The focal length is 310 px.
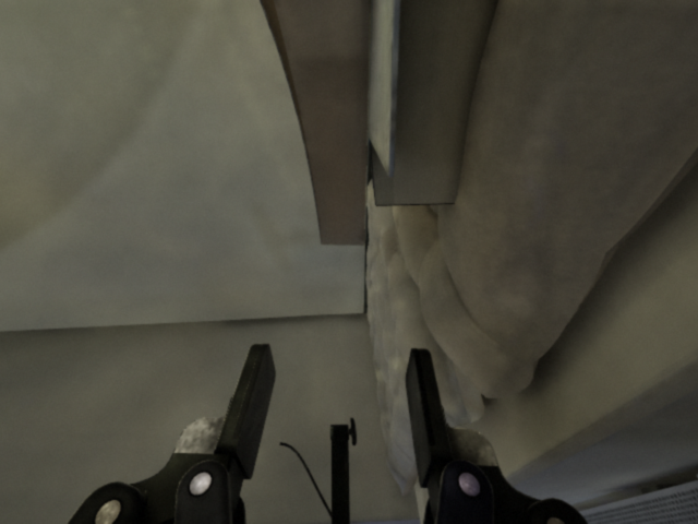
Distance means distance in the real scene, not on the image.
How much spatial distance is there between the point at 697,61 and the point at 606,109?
0.016 m

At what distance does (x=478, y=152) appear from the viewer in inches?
4.49

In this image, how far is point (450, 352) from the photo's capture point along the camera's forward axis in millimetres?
211

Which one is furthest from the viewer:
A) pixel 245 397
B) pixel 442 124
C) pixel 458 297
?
pixel 458 297

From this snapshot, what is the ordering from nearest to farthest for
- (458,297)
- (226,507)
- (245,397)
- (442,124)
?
1. (226,507)
2. (245,397)
3. (442,124)
4. (458,297)

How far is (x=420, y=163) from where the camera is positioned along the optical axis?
129mm

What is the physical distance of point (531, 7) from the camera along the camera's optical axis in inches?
3.09

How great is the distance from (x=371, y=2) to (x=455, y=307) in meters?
0.154

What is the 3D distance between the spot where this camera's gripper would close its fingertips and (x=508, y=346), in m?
0.099

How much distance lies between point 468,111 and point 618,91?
0.045 metres

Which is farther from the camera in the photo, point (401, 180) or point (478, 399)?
point (478, 399)

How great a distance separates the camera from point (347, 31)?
3.63 inches

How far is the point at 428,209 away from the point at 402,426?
283 millimetres

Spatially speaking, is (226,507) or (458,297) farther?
(458,297)

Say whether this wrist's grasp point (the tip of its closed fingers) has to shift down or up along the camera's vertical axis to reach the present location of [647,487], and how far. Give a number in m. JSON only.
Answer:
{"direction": "down", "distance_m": 0.239}

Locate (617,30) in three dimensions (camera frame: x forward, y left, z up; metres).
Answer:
(0.069, -0.060, 0.052)

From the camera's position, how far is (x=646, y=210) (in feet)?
0.309

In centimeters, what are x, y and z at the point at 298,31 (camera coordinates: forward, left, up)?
(9.2, 1.5, 6.9)

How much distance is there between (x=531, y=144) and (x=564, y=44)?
0.086 feet

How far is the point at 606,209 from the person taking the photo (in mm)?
97

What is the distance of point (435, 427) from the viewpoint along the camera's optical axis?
0.088 metres

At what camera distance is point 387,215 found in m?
0.446

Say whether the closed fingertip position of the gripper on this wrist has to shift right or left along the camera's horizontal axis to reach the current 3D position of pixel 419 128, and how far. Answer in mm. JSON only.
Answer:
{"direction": "right", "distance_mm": 31}

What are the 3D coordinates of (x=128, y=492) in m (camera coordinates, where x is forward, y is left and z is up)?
(0.072, 0.052, -0.055)

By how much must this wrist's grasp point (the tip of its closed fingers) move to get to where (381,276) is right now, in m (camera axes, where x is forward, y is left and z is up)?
(0.340, -0.053, 0.014)

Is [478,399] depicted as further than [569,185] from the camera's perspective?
Yes

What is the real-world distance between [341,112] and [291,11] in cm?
3.3
